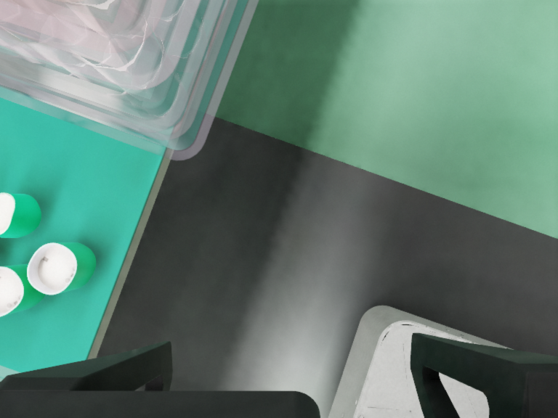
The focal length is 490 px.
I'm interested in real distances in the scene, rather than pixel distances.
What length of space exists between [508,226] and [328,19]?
2.009 ft

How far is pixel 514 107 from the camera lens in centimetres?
109.8

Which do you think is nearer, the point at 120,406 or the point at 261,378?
the point at 120,406

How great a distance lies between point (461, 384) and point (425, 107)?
594 millimetres

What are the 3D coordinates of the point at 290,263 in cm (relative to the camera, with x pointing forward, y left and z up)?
(106.9, -2.6, -12.0)

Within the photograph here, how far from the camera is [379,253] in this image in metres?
1.072

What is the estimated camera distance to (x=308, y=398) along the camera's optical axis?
10.1 centimetres

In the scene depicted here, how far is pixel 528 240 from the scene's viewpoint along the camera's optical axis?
107.5cm

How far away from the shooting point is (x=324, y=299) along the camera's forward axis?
3.495 ft

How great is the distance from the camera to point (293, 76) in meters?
1.100

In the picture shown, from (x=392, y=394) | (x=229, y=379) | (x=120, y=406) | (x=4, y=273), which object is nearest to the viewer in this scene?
(x=120, y=406)

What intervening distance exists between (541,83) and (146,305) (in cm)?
101.3

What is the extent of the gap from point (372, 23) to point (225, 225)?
1.854ft

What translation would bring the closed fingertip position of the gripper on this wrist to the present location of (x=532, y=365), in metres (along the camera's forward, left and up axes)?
(-0.076, -0.050, 0.020)

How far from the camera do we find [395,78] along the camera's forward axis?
3.612 feet

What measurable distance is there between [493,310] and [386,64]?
595 mm

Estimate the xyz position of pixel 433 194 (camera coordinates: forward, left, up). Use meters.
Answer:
(1.080, -0.342, 0.031)

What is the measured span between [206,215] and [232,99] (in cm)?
26.9

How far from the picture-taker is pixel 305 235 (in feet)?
3.521

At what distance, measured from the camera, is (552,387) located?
104mm

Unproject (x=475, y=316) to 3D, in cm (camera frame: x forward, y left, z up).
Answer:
(106.5, -42.9, -23.4)

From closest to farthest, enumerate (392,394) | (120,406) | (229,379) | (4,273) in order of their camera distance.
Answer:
(120,406) → (4,273) → (392,394) → (229,379)

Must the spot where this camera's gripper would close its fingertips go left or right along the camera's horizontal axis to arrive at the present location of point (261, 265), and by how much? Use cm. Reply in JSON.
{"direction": "left", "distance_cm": 4.2}

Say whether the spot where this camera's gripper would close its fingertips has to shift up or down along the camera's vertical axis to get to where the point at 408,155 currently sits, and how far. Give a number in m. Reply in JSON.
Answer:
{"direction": "up", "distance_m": 0.173}

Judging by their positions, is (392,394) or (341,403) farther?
(341,403)

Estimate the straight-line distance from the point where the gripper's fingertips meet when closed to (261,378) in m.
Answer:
0.929

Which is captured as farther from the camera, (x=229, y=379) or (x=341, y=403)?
(x=229, y=379)
